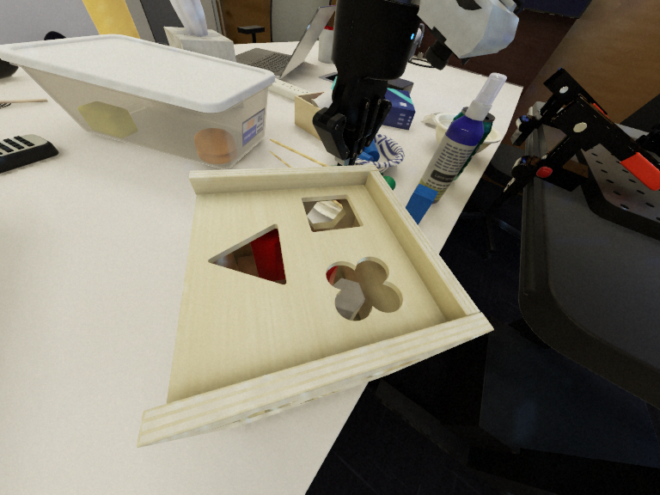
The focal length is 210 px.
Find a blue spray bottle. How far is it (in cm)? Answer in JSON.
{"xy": [456, 140], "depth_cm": 29.7}
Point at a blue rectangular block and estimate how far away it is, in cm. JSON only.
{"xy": [419, 204], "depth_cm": 29.7}
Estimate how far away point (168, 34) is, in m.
0.438
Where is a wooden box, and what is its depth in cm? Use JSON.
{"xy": [207, 411], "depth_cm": 6.3}
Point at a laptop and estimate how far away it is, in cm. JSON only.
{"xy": [255, 58], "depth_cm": 80.6}
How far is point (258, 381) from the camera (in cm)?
6.9
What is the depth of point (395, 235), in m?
0.140
